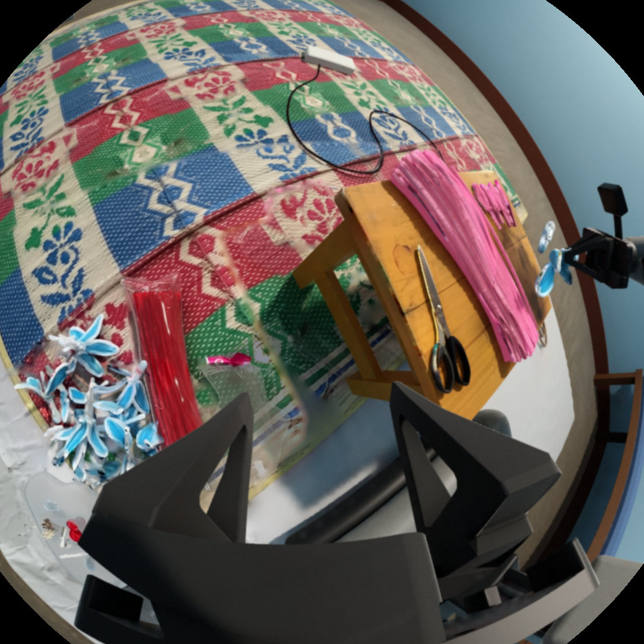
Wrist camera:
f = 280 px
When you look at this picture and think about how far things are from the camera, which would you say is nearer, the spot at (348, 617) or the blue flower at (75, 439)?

spot at (348, 617)

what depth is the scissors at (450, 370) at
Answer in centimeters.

26.7

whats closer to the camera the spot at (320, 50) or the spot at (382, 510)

spot at (382, 510)

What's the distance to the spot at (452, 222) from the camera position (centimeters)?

27.6

